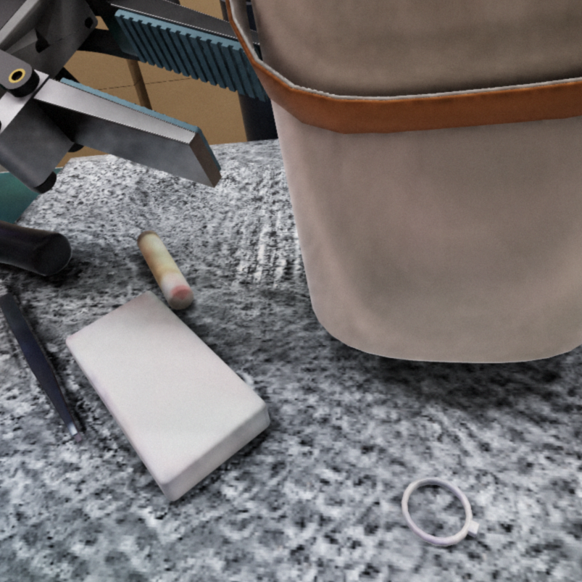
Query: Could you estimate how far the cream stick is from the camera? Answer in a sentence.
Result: The range from the camera to the cream stick is 26.1cm.
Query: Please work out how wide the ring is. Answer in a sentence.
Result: The width across the ring works out to 2.0cm.
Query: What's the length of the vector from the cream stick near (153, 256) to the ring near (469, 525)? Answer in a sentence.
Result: The actual distance between the cream stick near (153, 256) and the ring near (469, 525) is close to 18.0cm.
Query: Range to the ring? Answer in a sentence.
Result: The distance between the lens and the ring is 14.6cm.
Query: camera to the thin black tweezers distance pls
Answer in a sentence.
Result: The distance from the camera to the thin black tweezers is 21.7cm.
